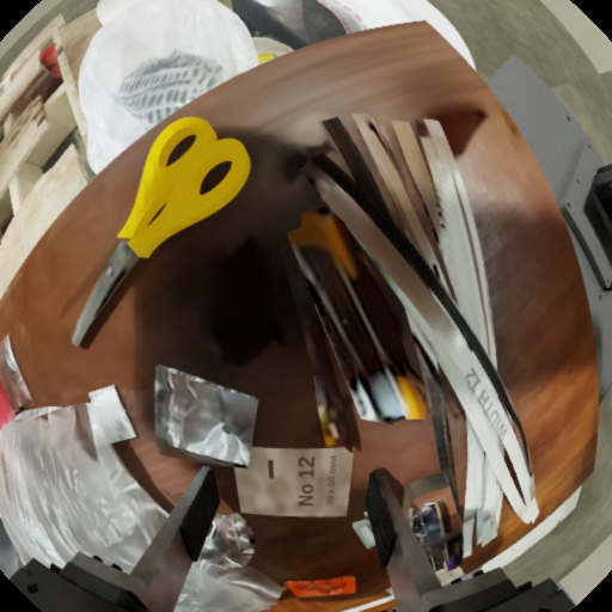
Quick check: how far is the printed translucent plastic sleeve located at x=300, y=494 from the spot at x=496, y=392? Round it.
5 in
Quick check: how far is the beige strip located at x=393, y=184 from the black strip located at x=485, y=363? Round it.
4 in
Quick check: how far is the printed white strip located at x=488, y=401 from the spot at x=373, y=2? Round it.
24 in
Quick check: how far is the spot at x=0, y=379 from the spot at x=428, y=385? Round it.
12 in
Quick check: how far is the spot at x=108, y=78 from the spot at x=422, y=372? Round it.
23 in
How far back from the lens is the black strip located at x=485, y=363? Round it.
4 in
